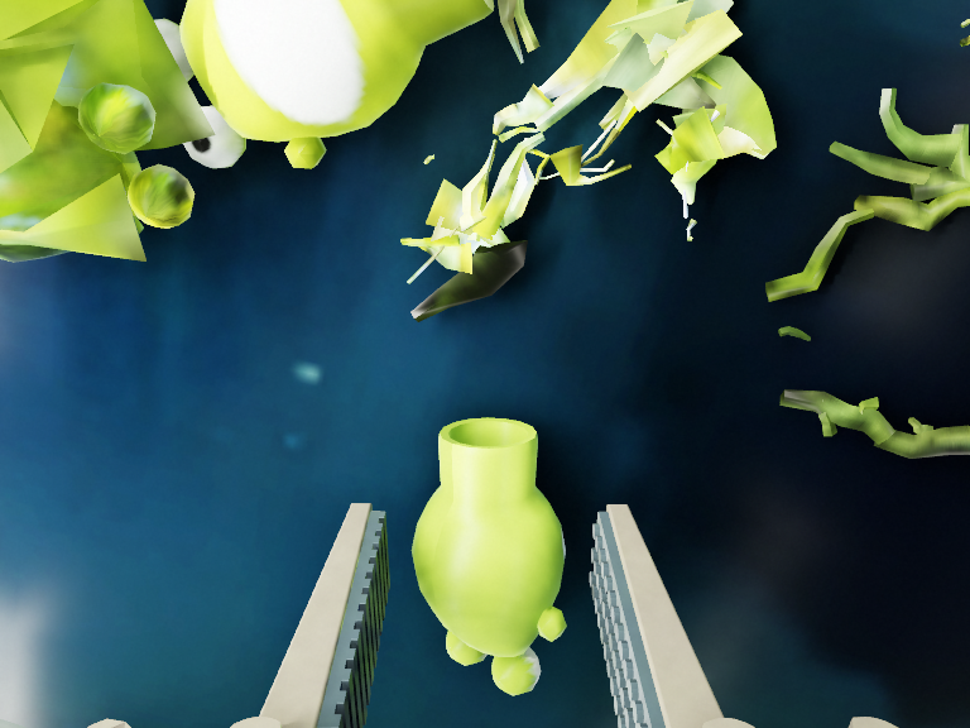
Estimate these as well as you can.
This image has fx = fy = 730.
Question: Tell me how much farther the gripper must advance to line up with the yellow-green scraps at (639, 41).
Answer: 0.3 inches

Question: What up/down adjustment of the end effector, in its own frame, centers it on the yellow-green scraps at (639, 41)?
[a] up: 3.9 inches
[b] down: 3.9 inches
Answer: a

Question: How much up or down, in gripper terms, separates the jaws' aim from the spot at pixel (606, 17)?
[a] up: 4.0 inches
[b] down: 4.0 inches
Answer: a

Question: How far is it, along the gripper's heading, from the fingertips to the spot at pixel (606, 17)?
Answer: 0.4 inches

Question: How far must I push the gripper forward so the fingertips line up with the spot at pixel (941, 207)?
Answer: 0.4 inches

